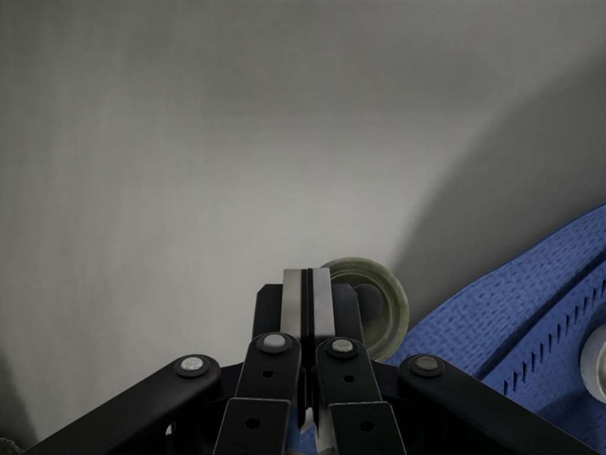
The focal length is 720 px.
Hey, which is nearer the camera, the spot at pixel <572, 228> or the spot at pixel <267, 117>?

the spot at pixel <572, 228>

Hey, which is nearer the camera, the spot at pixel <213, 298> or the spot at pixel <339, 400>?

the spot at pixel <339, 400>

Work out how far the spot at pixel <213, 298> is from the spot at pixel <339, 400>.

6.0 inches

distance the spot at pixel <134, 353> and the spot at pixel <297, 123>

4.5 inches

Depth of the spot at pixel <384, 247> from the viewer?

11.6 inches

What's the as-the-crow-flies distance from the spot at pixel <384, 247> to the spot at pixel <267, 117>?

2.8 inches

